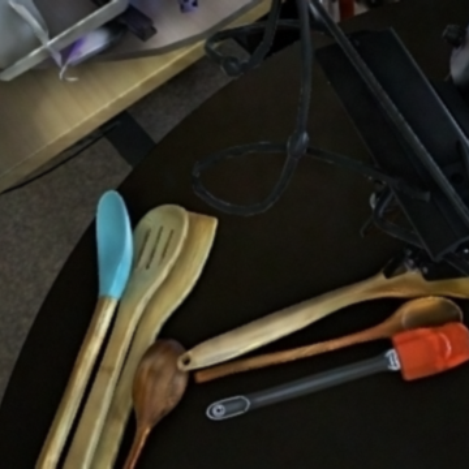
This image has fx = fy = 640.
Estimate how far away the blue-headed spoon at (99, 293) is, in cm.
53.5
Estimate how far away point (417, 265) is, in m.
0.455
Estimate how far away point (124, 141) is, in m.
1.503
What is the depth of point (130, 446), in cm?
52.0
